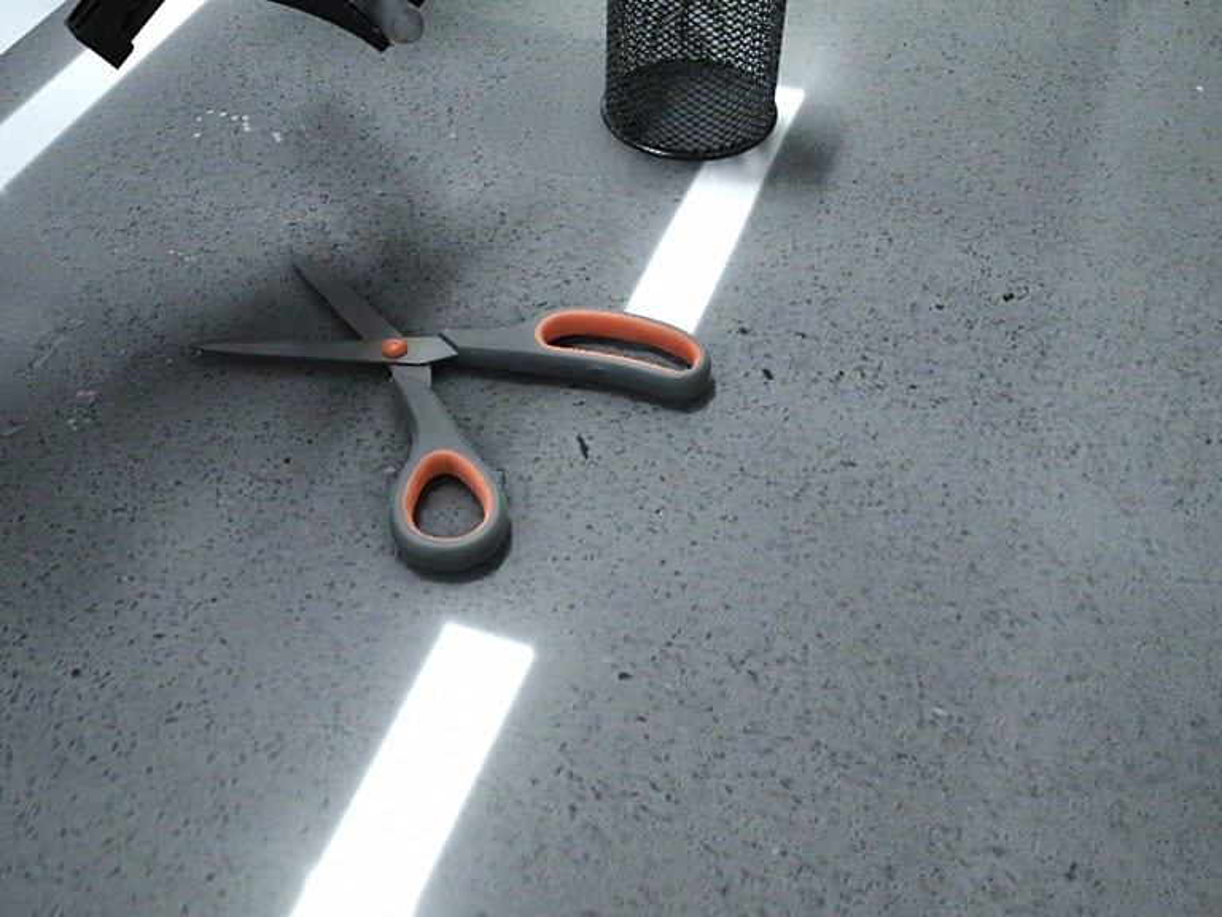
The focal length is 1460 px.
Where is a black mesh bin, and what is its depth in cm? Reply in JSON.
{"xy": [646, 113], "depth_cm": 67.8}
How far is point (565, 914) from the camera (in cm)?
40.8
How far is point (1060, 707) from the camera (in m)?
0.459
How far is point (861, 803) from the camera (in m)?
0.434
